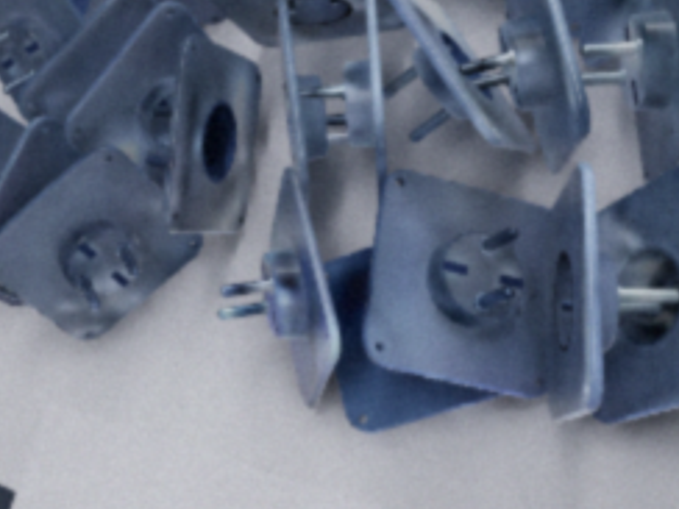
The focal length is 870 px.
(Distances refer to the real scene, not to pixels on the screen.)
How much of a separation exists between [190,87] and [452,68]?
0.271 ft

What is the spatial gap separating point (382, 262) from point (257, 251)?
0.245ft

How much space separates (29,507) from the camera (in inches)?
12.59

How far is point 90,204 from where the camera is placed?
301 mm

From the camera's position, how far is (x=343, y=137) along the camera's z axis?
0.30 metres

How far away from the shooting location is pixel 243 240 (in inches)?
13.17

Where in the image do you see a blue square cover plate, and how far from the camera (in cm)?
[313,354], 27.4 cm

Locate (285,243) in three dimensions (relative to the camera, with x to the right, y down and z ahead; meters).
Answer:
(-0.019, -0.004, 0.292)

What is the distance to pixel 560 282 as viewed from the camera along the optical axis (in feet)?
0.88

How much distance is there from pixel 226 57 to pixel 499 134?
0.10 meters

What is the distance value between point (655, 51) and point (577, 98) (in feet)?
0.11

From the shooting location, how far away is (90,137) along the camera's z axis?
30.6cm

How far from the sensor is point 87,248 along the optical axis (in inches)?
11.79

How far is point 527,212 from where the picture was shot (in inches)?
11.63

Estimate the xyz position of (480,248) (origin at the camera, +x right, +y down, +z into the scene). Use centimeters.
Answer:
(4.3, -0.2, 27.4)
